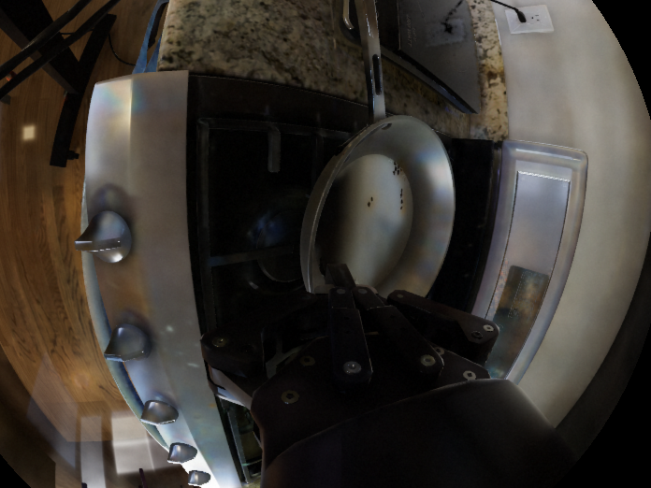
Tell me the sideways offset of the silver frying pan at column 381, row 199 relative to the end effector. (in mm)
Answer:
83 mm to the right
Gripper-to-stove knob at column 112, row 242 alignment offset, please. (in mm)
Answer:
174 mm to the left / 19 mm up
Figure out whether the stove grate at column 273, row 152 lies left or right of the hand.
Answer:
Left
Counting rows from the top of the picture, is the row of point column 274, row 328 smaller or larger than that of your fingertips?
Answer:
Larger
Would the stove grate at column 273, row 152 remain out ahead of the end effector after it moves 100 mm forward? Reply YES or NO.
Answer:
NO
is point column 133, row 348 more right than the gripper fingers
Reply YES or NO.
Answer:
NO
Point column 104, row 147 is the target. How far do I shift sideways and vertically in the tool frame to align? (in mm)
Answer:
191 mm to the left / 98 mm up
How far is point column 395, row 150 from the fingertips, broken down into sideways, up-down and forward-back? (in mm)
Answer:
103 mm to the right / 95 mm up / 160 mm forward
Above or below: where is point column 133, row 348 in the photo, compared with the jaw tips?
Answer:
Below
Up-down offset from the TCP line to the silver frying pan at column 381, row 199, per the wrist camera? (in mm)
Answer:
32 mm up
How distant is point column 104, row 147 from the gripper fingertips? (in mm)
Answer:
216 mm
